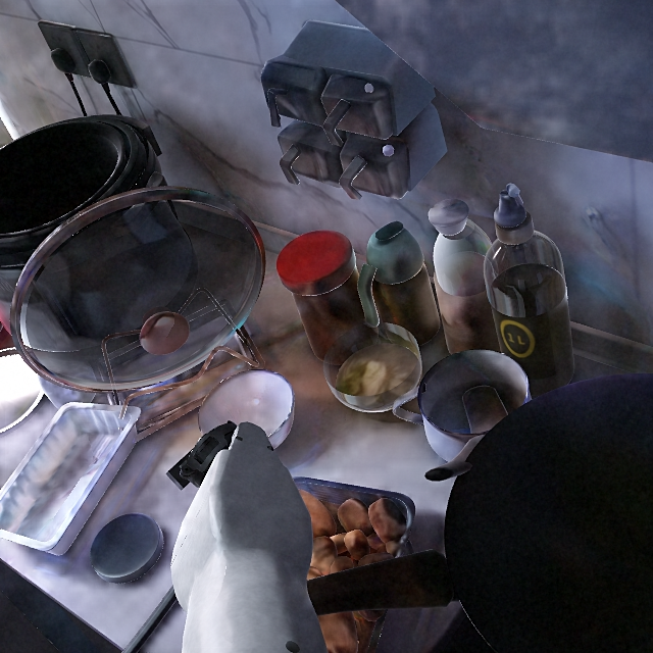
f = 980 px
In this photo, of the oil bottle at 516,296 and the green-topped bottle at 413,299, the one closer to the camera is the oil bottle.
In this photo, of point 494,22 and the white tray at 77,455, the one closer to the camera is point 494,22.
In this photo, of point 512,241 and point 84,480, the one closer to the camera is point 512,241.
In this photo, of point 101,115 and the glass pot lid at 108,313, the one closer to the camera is the glass pot lid at 108,313.
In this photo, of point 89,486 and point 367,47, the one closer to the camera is point 367,47.
